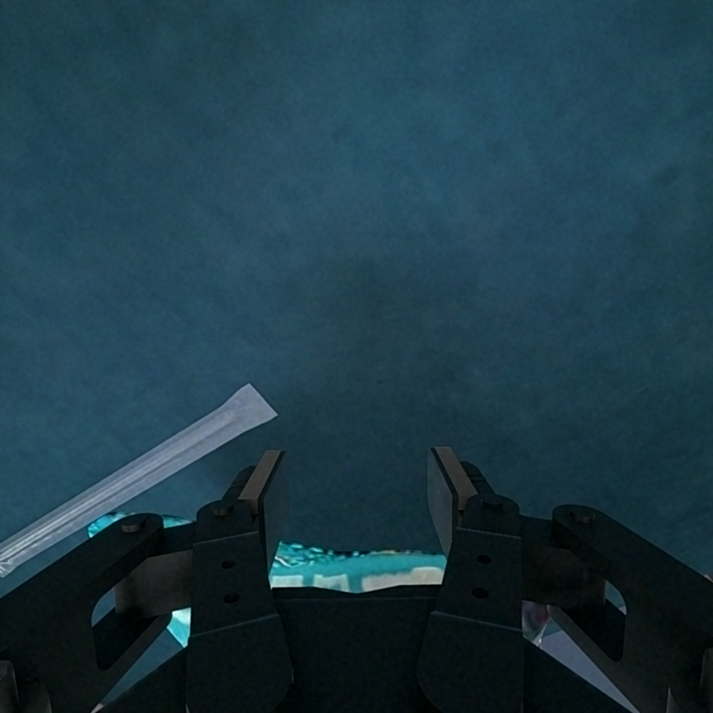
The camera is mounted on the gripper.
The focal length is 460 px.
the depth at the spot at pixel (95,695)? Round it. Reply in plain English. 3 inches from the camera.
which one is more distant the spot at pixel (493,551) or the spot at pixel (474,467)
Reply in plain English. I think the spot at pixel (474,467).
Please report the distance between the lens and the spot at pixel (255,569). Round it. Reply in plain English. Depth: 3 inches.
